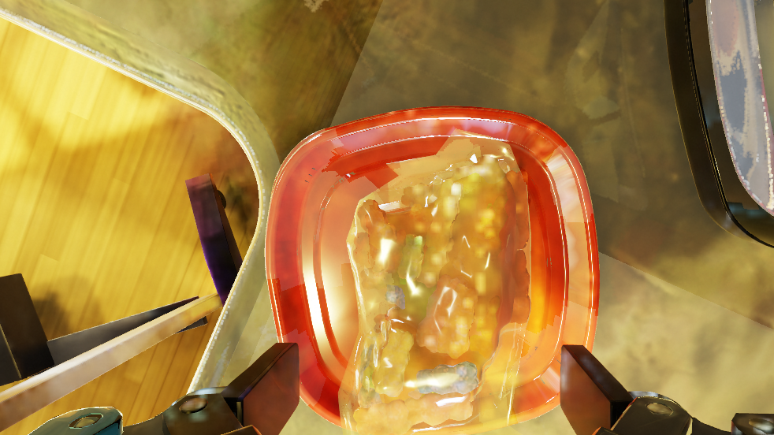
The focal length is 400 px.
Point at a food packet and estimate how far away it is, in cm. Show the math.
Pixel: (447, 321)
Endpoints: (355, 290), (531, 287)
Apparent size = sqrt((531 - 355)**2 + (290 - 287)**2) = 176 px
Physical size ~ 8.2 cm
Distance = focal length * physical size / apparent size = 400 * 8.2 / 176 = 18.6 cm
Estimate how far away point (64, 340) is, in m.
1.044
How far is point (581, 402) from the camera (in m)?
0.112
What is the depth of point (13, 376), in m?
0.966
